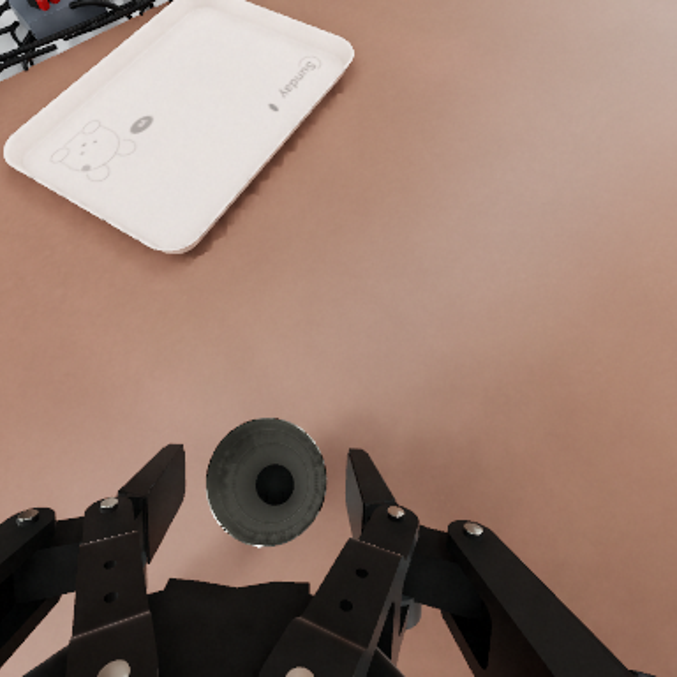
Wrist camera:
is the white rectangular tray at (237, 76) more right than the gripper fingers
True or false?

false

How far apart are the jaw tips and the metal jigger? (Unit: millimetres) Answer in a sentence.

The distance separating the metal jigger from the fingertips is 44 mm.

to point at the spot at (549, 201) how must the gripper move in left right and up down
(Unit: millimetres) Answer in a sentence.

In the plane perpendicular to the gripper's axis, the tool must move to align with the spot at (549, 201) by 234 mm to the right and 144 mm up.

Determine the left-right offset of the spot at (566, 491) from the fingertips. (Unit: millimetres) Answer in a sentence.

The left/right displacement of the spot at (566, 491) relative to the tool tip is 190 mm to the right.

Need the vertical delta between the gripper's pointing axis and the white rectangular tray in gripper coordinates. (Unit: millimetres) Answer in a sentence.

In the gripper's frame, the white rectangular tray sits relative to its pointing line, up or down, at 287 mm up.

Tell me whether the spot at (566, 491) is above or below the gripper axis in the wrist view, and how far. (Unit: millimetres) Answer in a sentence.

In the end effector frame, the vertical misalignment between the approach axis and the spot at (566, 491) is 62 mm down.

How much approach distance remains between the fingertips and the white rectangular tray? (Unit: millimetres) Answer in a sentence.

The approach-axis offset between the TCP and the white rectangular tray is 287 mm.

